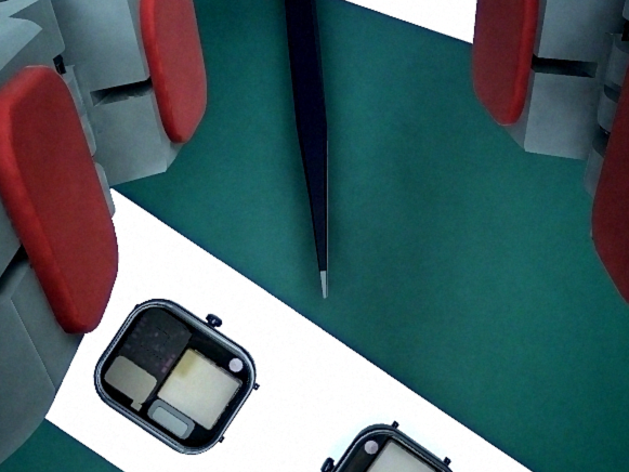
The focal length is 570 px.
1. Point (550, 316) from point (191, 240), distance, in cm?
12.0 centimetres
2. Point (574, 36) from point (202, 237), distance, in cm?
12.5 centimetres
3. Point (289, 135) from point (182, 351), distance, in cm?
7.7 centimetres
4. Say which is more distant from the camera: point (191, 240) or point (574, 36).
point (191, 240)
5. Give me the range from the camera to point (182, 351). (Unit: cm)
17.7 centimetres
